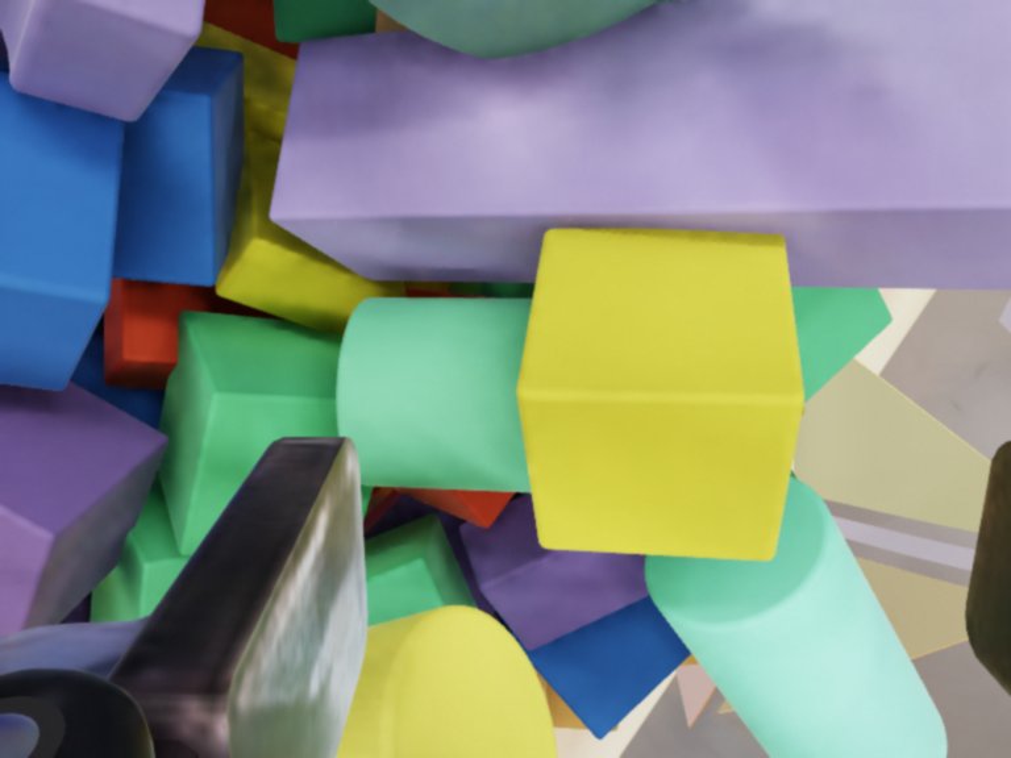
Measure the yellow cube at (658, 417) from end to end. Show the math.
Actual size ≈ 4.9 cm
Endpoints: (652, 555), (667, 229)
Size in the image = sqrt((667 - 652)^2 + (555 - 229)^2) = 326 px
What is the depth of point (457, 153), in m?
0.143
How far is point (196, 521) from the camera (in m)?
0.165
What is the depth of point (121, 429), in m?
0.168
